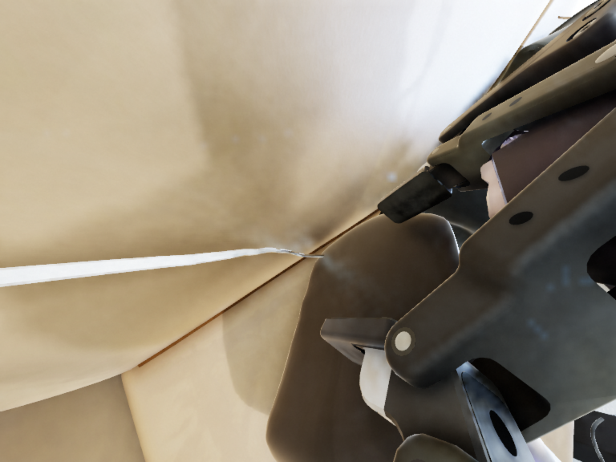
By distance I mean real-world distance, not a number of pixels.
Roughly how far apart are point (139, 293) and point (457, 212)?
0.35 m

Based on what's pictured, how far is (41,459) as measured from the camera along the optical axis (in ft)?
0.36

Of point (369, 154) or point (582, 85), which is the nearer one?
point (582, 85)

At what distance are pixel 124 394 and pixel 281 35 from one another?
32.9 centimetres

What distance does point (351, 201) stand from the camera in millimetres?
197

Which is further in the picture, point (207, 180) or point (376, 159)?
point (376, 159)

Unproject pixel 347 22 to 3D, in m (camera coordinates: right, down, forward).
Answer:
(0.016, -0.084, 0.072)

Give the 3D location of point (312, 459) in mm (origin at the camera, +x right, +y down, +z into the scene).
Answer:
(2, 124, 96)

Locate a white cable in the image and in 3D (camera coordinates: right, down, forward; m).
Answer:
[20,273], at (-0.063, 0.009, 0.039)

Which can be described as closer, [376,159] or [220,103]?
[220,103]

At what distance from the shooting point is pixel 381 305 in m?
0.11

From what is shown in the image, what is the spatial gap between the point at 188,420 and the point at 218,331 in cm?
8.2

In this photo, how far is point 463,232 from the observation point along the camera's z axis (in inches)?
11.94

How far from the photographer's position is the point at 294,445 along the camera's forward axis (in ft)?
0.37

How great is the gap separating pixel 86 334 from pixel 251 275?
10.7 centimetres

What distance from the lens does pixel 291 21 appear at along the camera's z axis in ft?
0.20

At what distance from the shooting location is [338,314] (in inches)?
5.83

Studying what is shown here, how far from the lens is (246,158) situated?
0.08 meters
